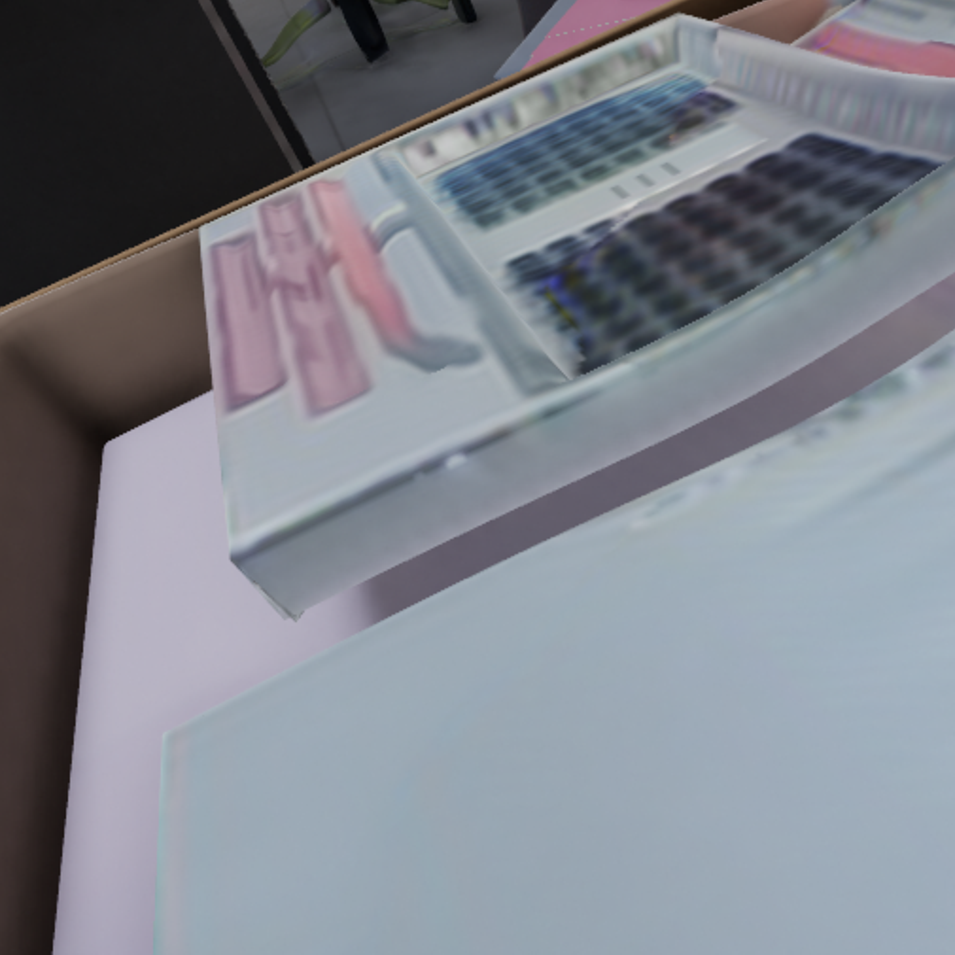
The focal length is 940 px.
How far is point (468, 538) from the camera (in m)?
0.184
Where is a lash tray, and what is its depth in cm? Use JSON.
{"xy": [422, 273], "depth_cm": 18.7}
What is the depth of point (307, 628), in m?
0.178
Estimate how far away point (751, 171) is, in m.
0.196
